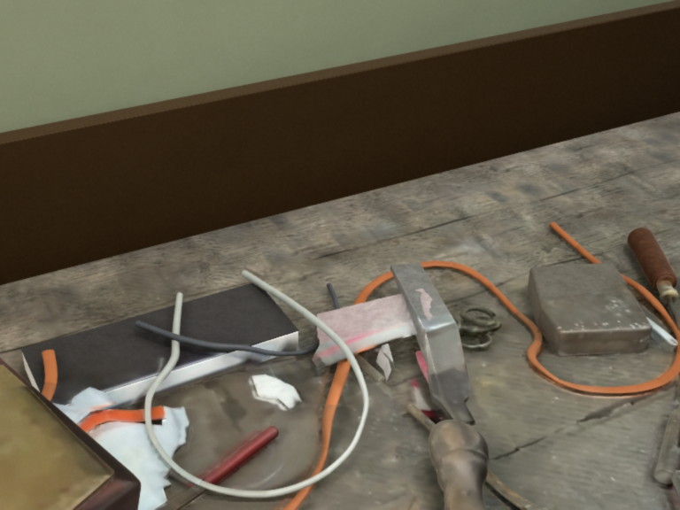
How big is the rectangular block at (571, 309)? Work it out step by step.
Actual size ≈ 6.6 cm
Endpoints: (534, 312), (639, 306)
Size in pixels = √((639 − 534)² + (312 − 306)²) = 105 px
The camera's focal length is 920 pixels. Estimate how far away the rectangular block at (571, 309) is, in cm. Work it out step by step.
Depth = focal length × actual size ÷ size in pixels = 920 × 6.6 ÷ 105 = 57.8 cm
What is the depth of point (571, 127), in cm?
85.9
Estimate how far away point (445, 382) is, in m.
0.520
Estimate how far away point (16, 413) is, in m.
0.428
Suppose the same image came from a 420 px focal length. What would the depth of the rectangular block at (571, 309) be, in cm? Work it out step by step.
Depth = focal length × actual size ÷ size in pixels = 420 × 6.6 ÷ 105 = 26.4 cm
